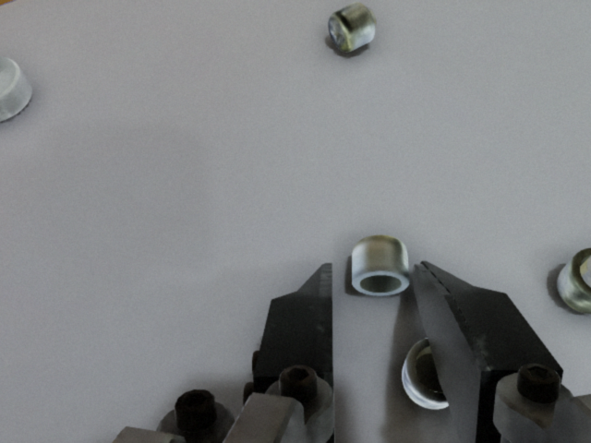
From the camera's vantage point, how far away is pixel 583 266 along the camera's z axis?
124 mm

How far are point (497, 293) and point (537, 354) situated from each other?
2.1 cm

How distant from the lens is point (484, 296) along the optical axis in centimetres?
9.7

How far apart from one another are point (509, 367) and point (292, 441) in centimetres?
3.8

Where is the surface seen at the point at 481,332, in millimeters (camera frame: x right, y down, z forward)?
(32, 19, 85)

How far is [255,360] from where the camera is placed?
9.4cm

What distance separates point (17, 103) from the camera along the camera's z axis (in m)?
0.177

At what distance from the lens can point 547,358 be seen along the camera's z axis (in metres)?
0.077

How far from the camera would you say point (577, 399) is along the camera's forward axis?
0.054 m

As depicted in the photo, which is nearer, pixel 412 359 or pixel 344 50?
pixel 412 359

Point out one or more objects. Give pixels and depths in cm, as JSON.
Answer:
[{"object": "short hollow silver cylinder", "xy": [375, 267], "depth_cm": 12.4}]

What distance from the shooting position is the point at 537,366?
0.220ft

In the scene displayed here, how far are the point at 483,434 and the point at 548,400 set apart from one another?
0.018 m

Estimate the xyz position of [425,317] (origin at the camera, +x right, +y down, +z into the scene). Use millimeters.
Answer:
(31, 23, 118)

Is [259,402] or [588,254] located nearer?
[259,402]

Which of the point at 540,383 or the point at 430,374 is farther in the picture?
the point at 430,374

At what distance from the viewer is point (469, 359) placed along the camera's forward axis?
0.265 ft
